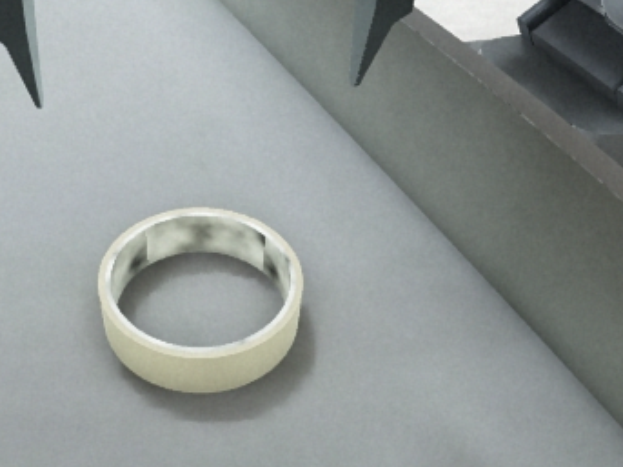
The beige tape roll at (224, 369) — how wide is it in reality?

Roughly 0.081 m

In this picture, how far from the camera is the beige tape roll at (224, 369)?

Roughly 0.258 m

